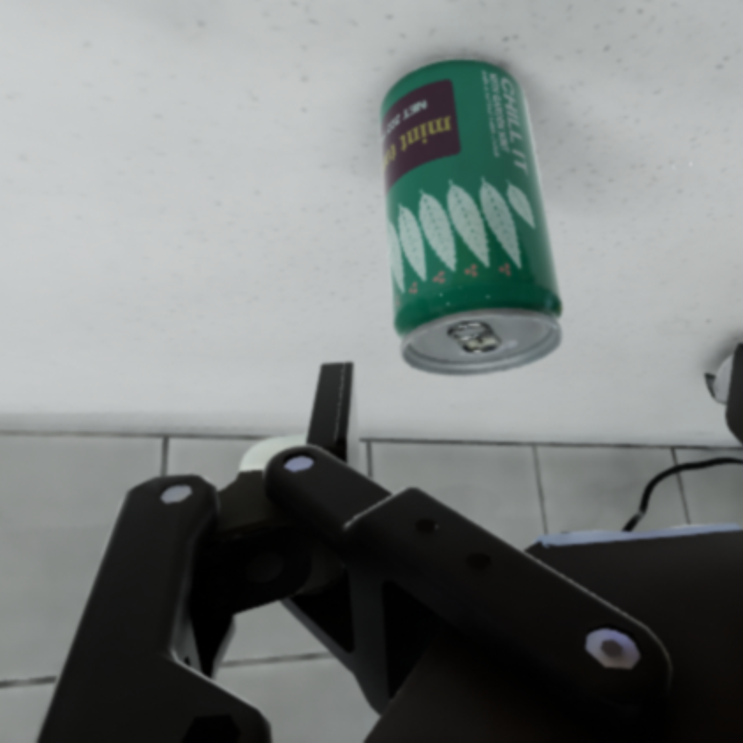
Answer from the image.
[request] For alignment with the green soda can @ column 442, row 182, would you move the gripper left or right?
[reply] Left
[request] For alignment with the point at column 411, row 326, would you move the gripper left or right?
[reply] Left
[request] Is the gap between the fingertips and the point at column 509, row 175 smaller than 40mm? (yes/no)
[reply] No
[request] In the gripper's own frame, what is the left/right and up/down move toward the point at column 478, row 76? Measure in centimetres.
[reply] Left 0.2cm, up 6.2cm
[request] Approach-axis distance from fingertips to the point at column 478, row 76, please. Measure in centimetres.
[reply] 10.6cm
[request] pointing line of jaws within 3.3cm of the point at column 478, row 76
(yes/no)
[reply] No
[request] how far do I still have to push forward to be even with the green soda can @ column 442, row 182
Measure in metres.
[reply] 0.076m
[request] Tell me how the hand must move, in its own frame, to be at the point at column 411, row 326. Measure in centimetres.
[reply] Left 2.7cm, down 1.1cm, forward 5.5cm
